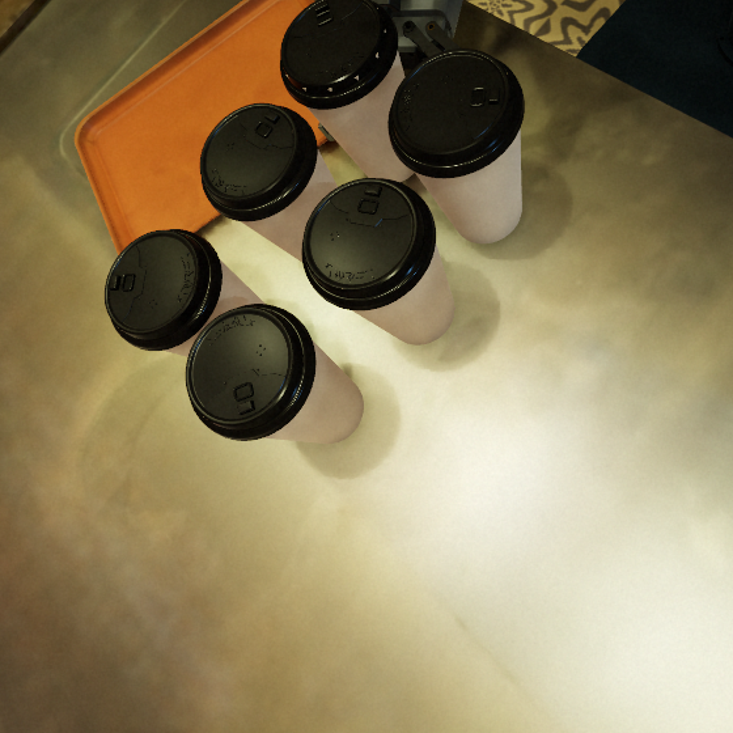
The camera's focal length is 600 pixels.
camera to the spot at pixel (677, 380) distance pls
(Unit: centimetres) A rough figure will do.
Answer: 43 centimetres
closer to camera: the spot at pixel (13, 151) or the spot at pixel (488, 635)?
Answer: the spot at pixel (488, 635)
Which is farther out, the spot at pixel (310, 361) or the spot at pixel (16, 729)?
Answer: the spot at pixel (16, 729)
